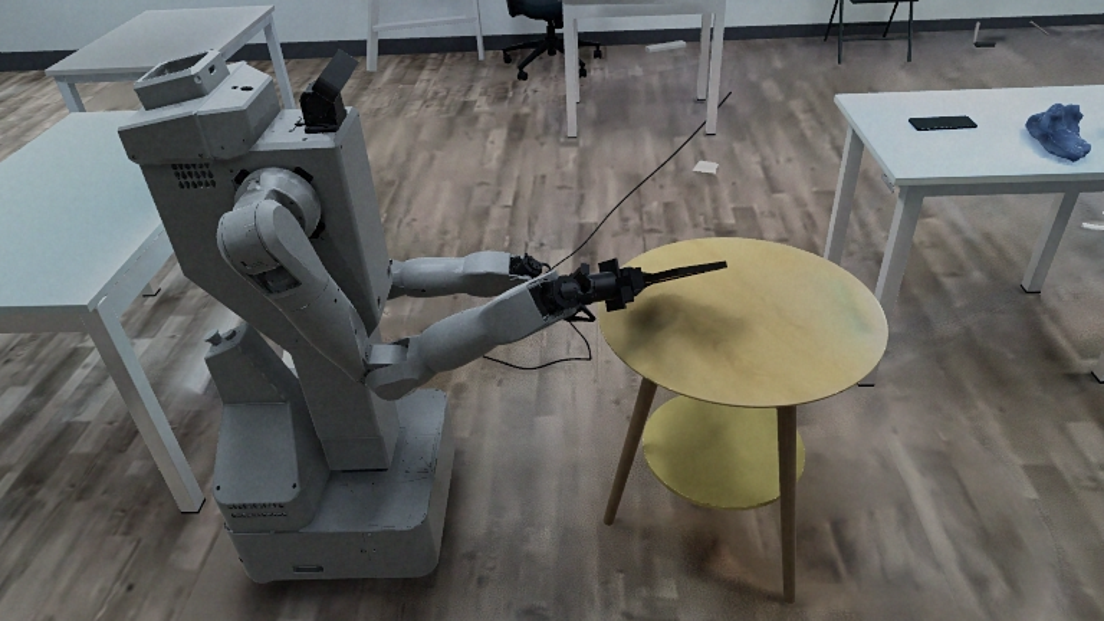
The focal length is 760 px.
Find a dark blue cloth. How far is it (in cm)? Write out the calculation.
Position in the image: (1064, 124)
Endpoints: (1048, 108), (1075, 161)
Size in the image = sqrt((1075 - 1048)^2 + (161 - 108)^2) = 59 px
True size: about 16.4 cm
Depth = focal length * true size / size in the image = 760 * 16.4 / 59 = 211.3 cm
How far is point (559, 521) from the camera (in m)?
2.119
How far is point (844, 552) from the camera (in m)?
1.991
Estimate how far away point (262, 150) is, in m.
1.406
